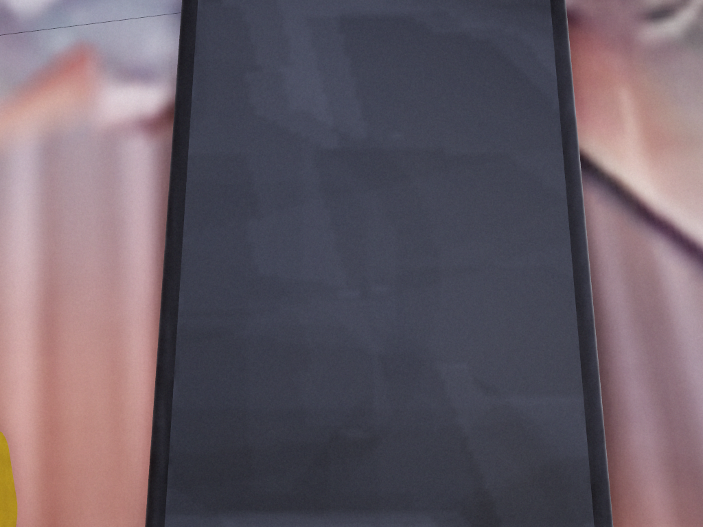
Query: Straight-line distance, the surface at (185, 79) to the surface at (264, 413)? Reply in plain English.
Result: I get 59 millimetres.
Query: Camera-to-surface at (607, 497) range? Reply in plain English.
Result: The camera is 104 millimetres from the surface at (607, 497).
Query: The surface at (259, 127) — depth? Reply in plain English.
Result: Somewhere near 119 millimetres.
Query: Depth of the surface at (544, 440) from the viewer? Reply in plain English.
Result: Approximately 106 millimetres.
Query: Would the surface at (190, 204) be more than 300 millimetres from the camera in this shot? Write 1 for yes and 0 for no.
Result: 0
Query: Need depth of the surface at (543, 381) from the camera. Reply in plain English.
Result: Depth: 108 millimetres.
